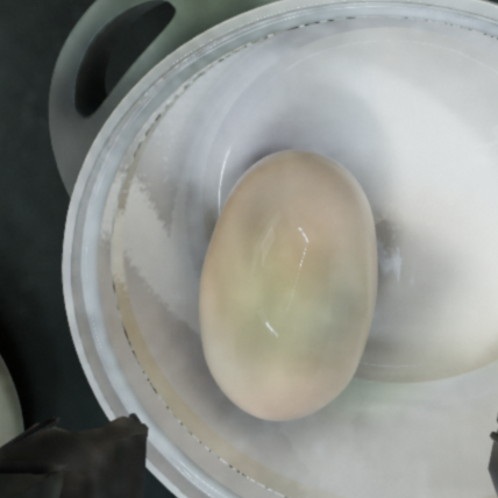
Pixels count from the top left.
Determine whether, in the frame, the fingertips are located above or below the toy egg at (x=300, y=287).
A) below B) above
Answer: A
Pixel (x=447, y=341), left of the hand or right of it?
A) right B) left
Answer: A
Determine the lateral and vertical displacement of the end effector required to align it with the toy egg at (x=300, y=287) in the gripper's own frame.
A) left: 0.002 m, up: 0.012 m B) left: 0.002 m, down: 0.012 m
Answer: A
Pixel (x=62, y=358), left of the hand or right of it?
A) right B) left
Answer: B
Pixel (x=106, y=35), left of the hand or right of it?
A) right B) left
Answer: B
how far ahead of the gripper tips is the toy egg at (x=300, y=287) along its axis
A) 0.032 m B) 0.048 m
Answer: A
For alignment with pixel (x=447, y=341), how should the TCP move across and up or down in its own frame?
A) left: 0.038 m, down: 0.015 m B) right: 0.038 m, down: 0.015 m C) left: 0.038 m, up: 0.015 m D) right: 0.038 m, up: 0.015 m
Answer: B
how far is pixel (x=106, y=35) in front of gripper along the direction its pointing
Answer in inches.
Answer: 1.1 in
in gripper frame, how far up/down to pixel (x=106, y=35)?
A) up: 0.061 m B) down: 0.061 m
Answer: A
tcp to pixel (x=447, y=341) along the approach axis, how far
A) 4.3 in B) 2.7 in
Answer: B
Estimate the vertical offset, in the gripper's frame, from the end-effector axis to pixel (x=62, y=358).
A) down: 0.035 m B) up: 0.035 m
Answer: A
